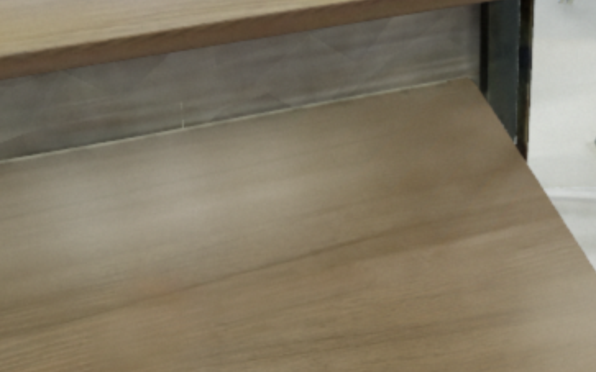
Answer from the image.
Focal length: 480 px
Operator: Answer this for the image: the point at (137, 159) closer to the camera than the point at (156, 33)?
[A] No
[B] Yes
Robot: [A] No
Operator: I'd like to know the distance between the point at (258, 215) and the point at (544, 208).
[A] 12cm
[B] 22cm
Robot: [B] 22cm
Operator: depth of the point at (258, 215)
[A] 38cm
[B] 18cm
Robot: [A] 38cm
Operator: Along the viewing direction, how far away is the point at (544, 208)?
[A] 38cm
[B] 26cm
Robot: [A] 38cm
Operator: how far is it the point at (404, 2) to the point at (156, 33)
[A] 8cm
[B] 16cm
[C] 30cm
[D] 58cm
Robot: [B] 16cm
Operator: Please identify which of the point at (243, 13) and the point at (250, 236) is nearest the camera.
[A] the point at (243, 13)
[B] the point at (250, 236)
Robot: [A] the point at (243, 13)
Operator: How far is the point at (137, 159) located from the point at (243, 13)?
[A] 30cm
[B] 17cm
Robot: [B] 17cm
